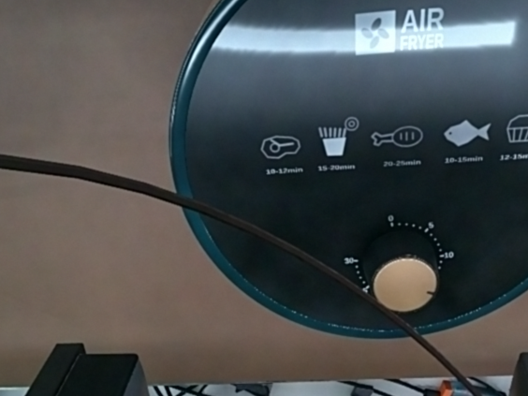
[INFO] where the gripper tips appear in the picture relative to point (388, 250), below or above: below
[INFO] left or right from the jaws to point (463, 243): right
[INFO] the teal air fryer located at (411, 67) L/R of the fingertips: right
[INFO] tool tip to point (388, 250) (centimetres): 17.1
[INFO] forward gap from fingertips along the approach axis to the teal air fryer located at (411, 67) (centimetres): 16.7
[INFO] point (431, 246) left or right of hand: right
